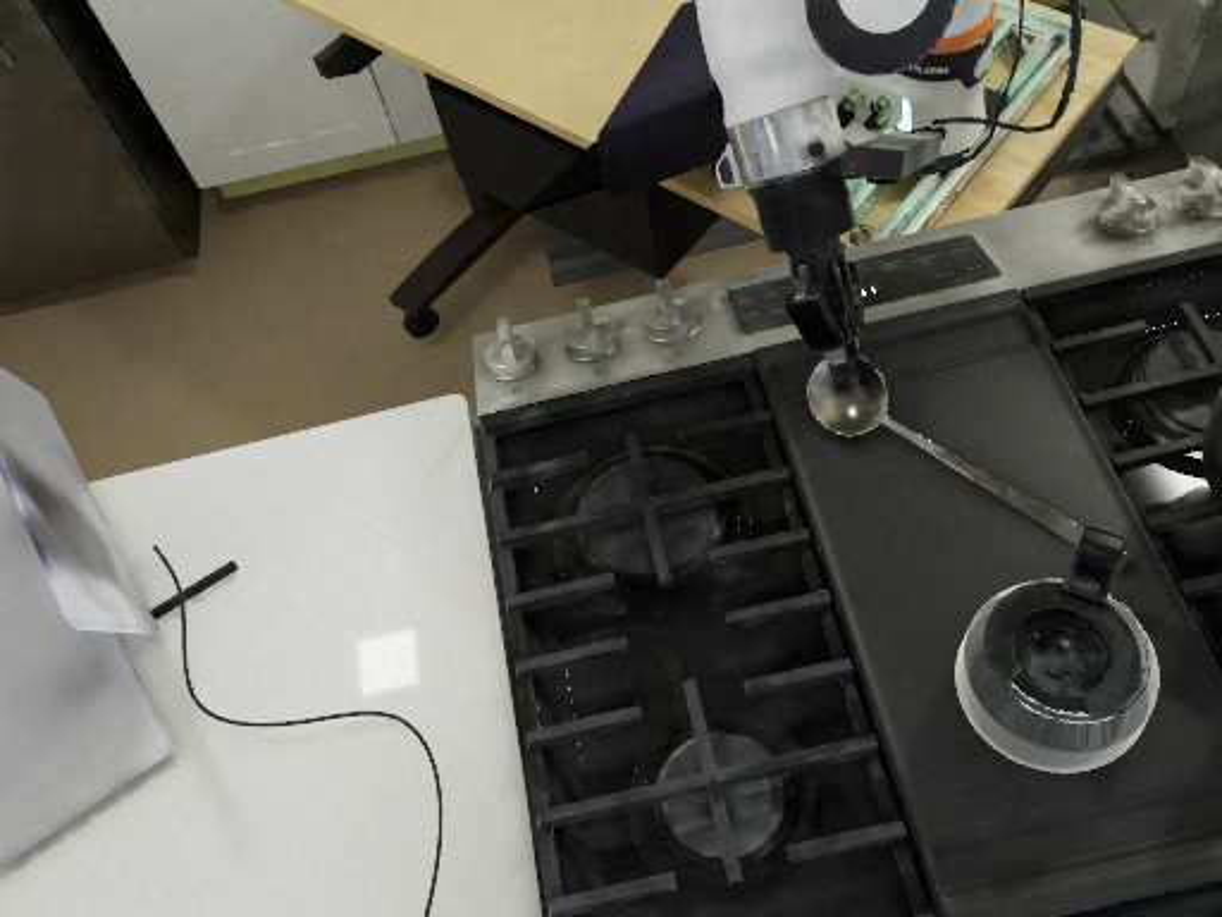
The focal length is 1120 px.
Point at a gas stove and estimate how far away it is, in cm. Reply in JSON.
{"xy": [659, 383], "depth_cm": 99.2}
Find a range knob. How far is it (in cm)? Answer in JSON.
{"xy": [1194, 189], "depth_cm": 104.6}
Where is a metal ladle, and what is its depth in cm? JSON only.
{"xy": [867, 404], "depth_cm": 92.7}
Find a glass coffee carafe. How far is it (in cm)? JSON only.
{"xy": [1025, 719], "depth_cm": 71.4}
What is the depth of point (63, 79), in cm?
207.4
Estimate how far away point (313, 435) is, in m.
1.050
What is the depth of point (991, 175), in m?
1.373
